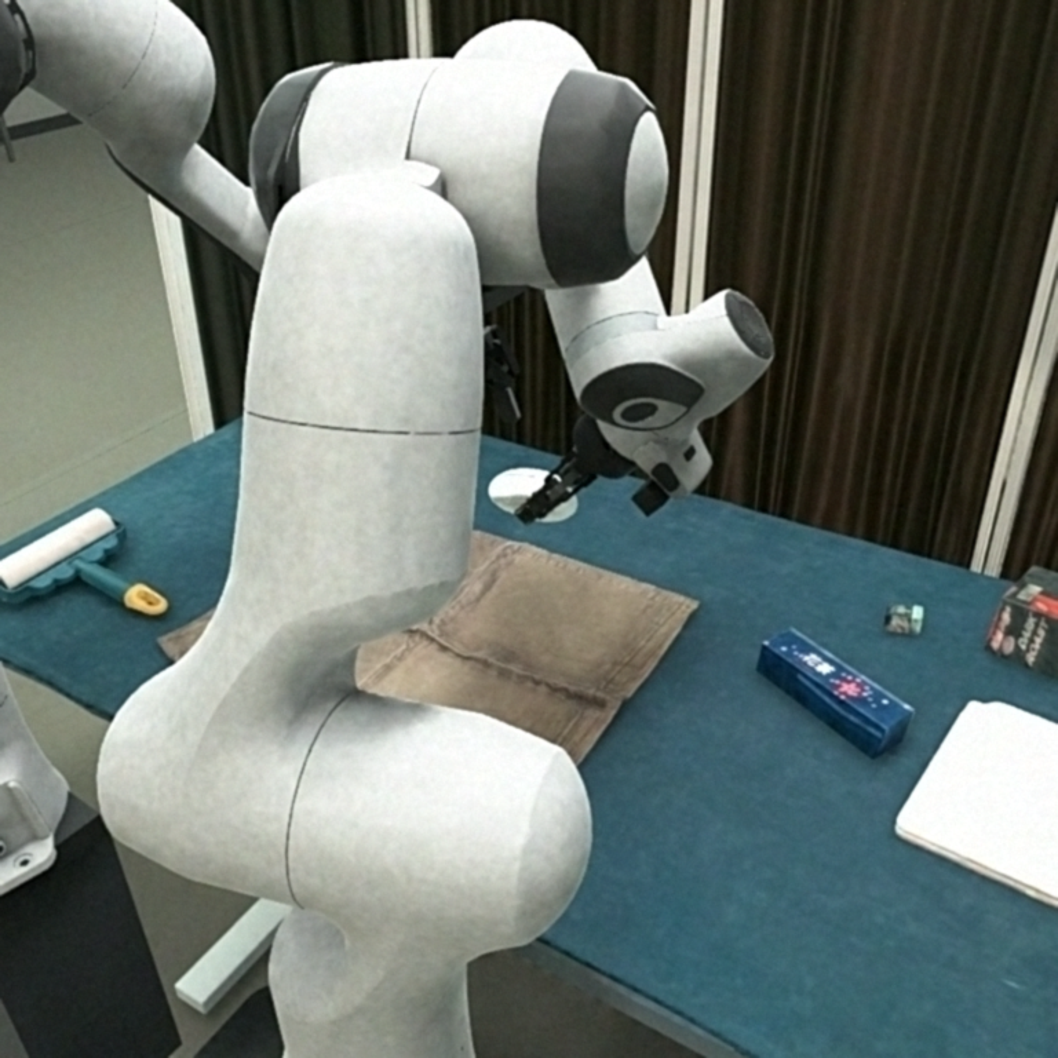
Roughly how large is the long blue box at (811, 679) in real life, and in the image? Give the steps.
Physical size ≈ 16.8 cm
Edges: (761, 646), (902, 740)
Apparent size = √((902 − 761)² + (740 − 646)²) = 169 px
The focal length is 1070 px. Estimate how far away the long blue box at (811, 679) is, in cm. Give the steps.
Distance = focal length × physical size / apparent size = 1070 × 16.8 / 169 = 106.4 cm
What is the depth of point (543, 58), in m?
0.586
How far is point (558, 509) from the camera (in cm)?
113.5
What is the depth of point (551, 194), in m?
0.491
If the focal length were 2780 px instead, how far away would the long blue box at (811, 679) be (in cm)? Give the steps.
Distance = focal length × physical size / apparent size = 2780 × 16.8 / 169 = 276.4 cm
